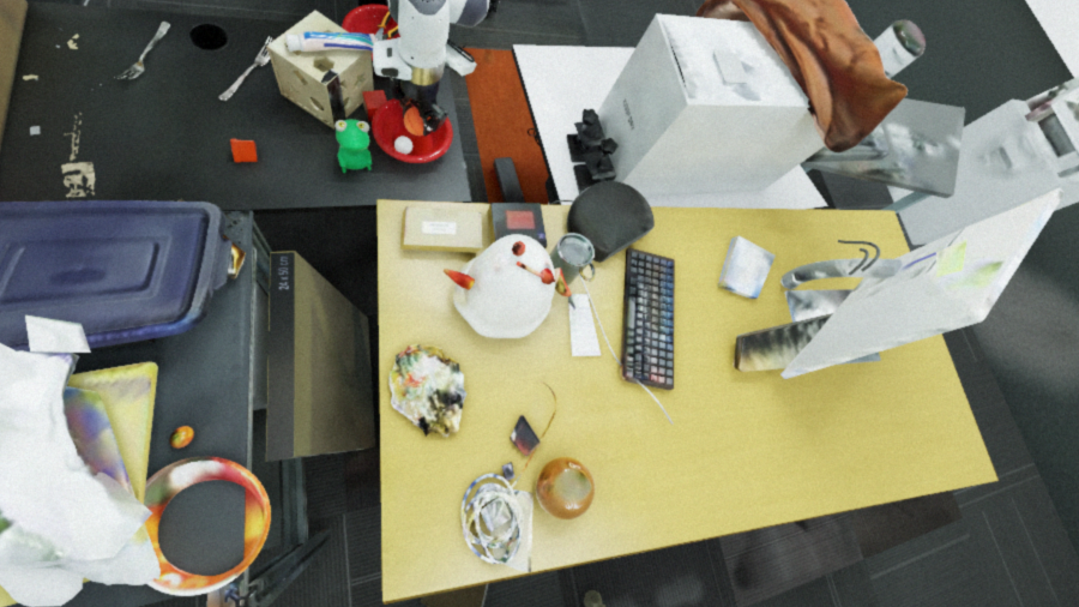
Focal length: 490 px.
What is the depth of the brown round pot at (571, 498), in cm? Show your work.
Physical span ~ 10.8 cm
Edges: (535, 488), (594, 488)
Span in the image = 594 - 535 = 59 px
Distance from the camera = focal length * physical span / span in the image = 490 * 10.8 / 59 = 89.7 cm
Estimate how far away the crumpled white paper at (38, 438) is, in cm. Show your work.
Physical span ~ 35.8 cm
Edges: (26, 315), (55, 605)
Span in the image = sqrt((55 - 26)**2 + (605 - 315)**2) = 291 px
Distance from the camera = focal length * physical span / span in the image = 490 * 35.8 / 291 = 60.3 cm
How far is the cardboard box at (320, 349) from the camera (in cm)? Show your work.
Physical span ~ 42.5 cm
Edges: (320, 274), (320, 454)
Span in the image = 454 - 274 = 180 px
Distance from the camera = focal length * physical span / span in the image = 490 * 42.5 / 180 = 115.7 cm
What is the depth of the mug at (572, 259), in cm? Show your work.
Physical span ~ 9.9 cm
Edges: (568, 232), (575, 278)
Span in the image = sqrt((575 - 568)**2 + (278 - 232)**2) = 47 px
Distance from the camera = focal length * physical span / span in the image = 490 * 9.9 / 47 = 103.2 cm
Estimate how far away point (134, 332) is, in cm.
70.6
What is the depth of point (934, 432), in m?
1.283
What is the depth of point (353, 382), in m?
1.398
